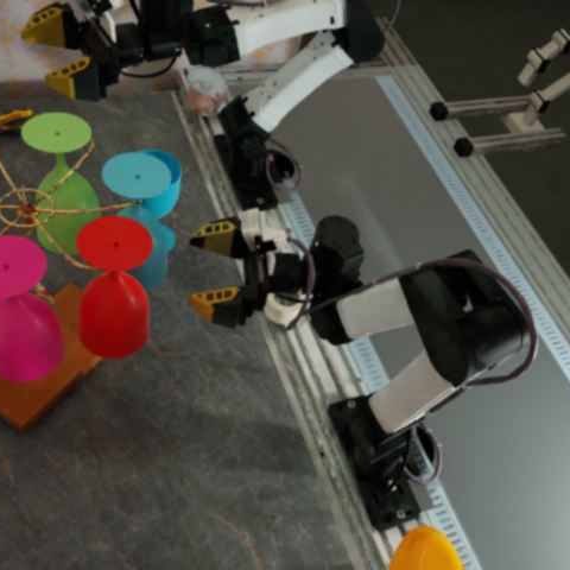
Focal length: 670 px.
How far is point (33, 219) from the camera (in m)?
0.727
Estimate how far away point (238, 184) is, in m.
1.261
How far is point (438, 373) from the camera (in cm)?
70.5
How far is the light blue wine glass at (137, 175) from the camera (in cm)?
77.5
